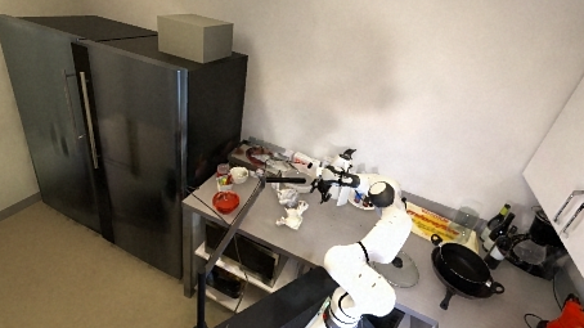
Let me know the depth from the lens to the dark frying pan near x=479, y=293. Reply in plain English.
162 centimeters from the camera.
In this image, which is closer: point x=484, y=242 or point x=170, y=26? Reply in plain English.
Point x=170, y=26 is closer.
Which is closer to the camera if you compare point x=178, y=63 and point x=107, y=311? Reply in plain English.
Point x=178, y=63 is nearer the lens.
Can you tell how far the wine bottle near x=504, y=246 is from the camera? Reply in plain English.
Close to 168 centimeters.
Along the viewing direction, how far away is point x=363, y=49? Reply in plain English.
The depth is 171 centimeters.
